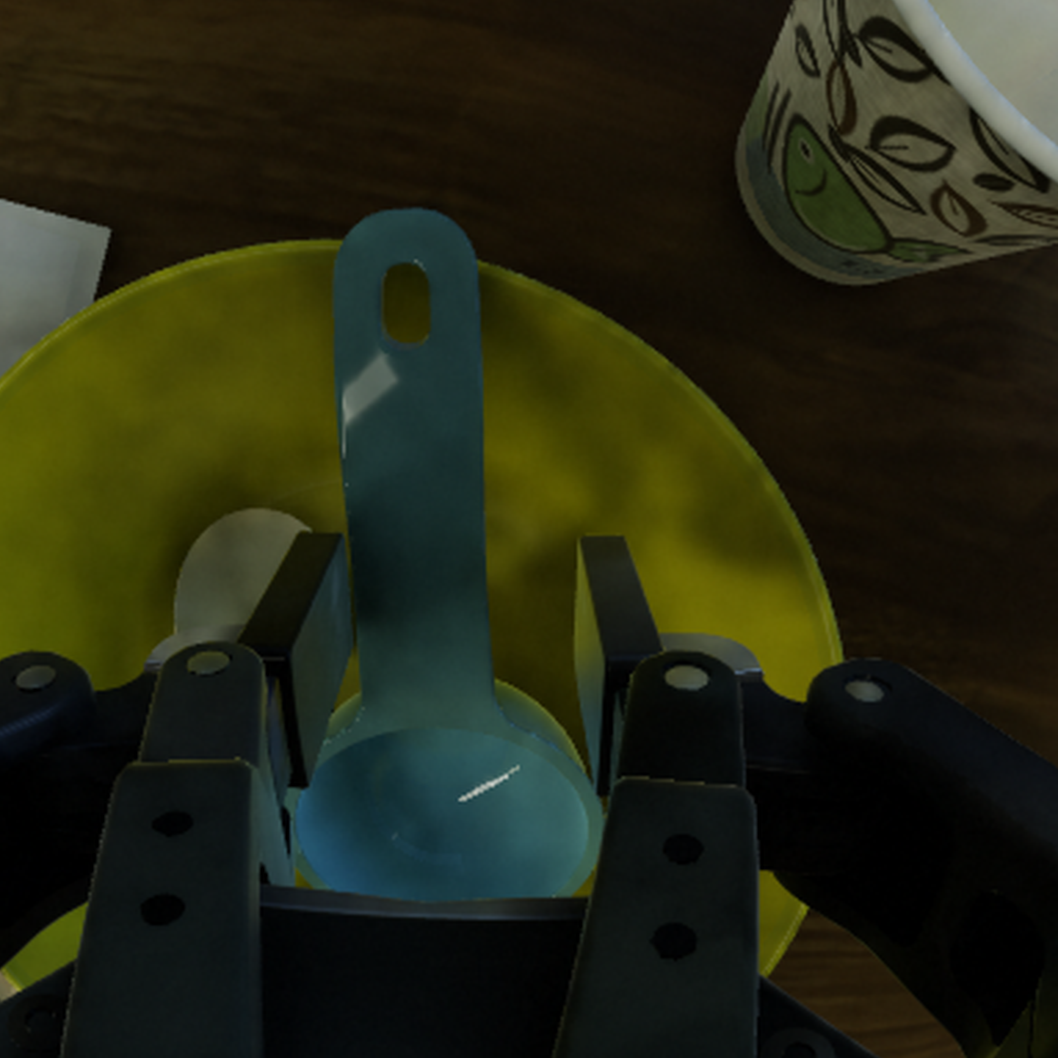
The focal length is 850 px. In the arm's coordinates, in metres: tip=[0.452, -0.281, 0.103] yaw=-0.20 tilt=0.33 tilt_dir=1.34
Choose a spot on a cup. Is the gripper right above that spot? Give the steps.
Cup: at (1015, 26)
Going straight down, the gripper lands at: (462, 586)
Error right in the picture ≈ 0.121 m
Error up in the picture ≈ 0.115 m
Picture right, in the arm's axes = (cos(yaw), sin(yaw)) = (cos(-0.20), sin(-0.20)) = (0.980, -0.199)
Picture up, in the arm's axes = (-sin(yaw), cos(yaw)) = (0.199, 0.980)
Move = error right * picture right + error up * picture up = 0.121 * (0.980, -0.199) + 0.115 * (0.199, 0.980) = (0.141, 0.089) m
Target = tip + move = (0.452, -0.281) + (0.141, 0.089) = (0.593, -0.192) m
Distance to move = sqrt(0.141^2 + 0.089^2) = 0.167 m
Lined up (within 0.02 m)? 0.167 >= 0.02, so no
